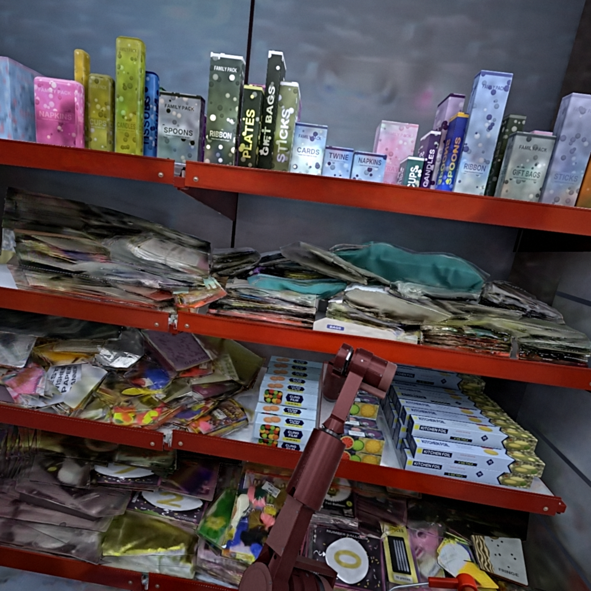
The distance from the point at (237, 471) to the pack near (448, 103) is 47.4 in.
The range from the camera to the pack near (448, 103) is 29.0 in.
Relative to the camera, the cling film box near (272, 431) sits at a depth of 34.2 in.
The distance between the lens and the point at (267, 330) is 30.9 in.
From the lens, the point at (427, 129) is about 44.8 in away.
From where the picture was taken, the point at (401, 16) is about 42.2 in away.
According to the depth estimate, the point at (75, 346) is 41.5 in from the camera.
